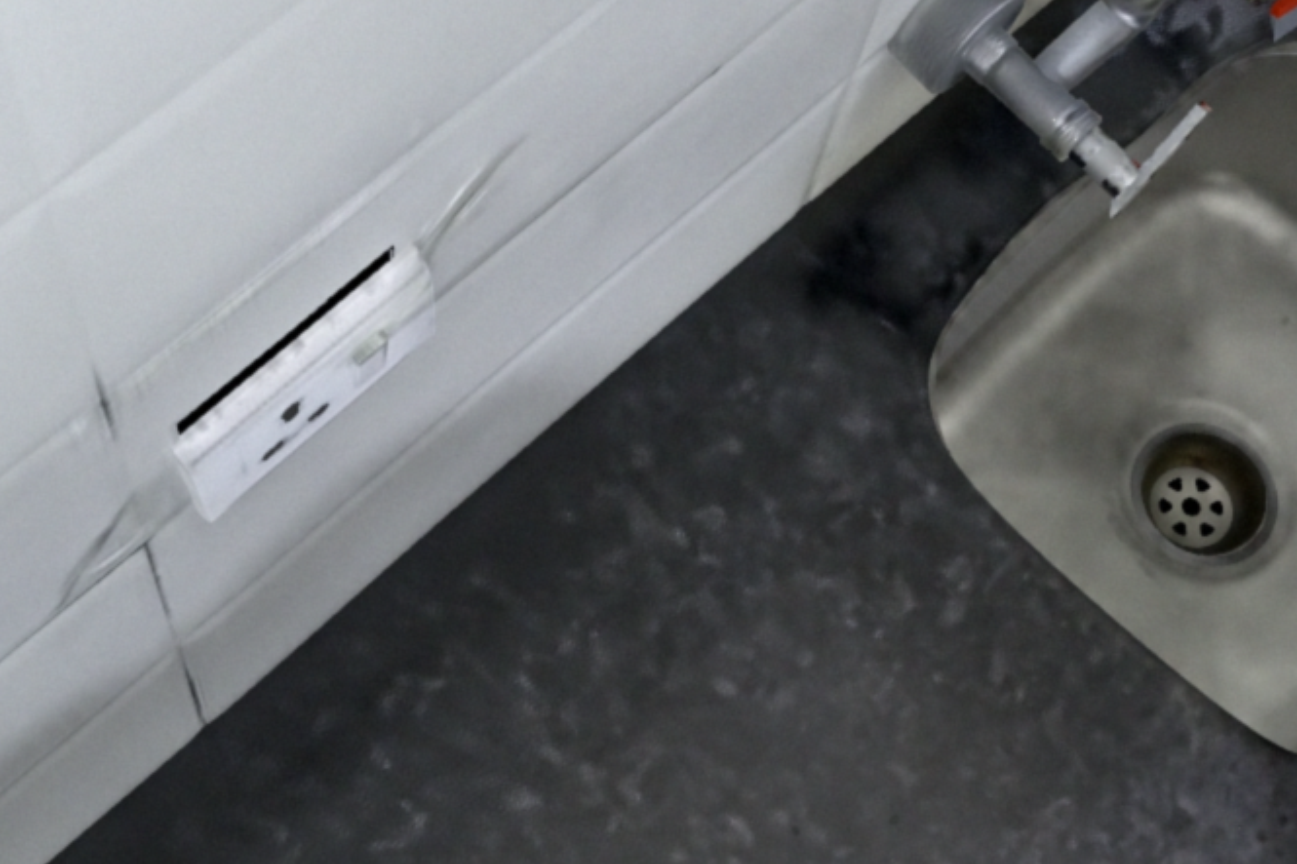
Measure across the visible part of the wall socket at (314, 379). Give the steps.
True span ≈ 12.3 cm
Endpoints: (187, 485), (432, 281)
Apparent span = √((432 - 187)² + (485 - 281)²) = 319 px
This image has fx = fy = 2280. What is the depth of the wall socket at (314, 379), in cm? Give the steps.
Distance from the camera = focal length × true span / apparent span = 2280 × 12.3 / 319 = 87.9 cm
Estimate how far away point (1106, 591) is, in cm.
149.0
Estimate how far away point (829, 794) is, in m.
1.203
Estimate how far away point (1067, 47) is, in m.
1.195
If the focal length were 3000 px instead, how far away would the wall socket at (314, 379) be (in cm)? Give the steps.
Distance from the camera = focal length × true span / apparent span = 3000 × 12.3 / 319 = 115.7 cm
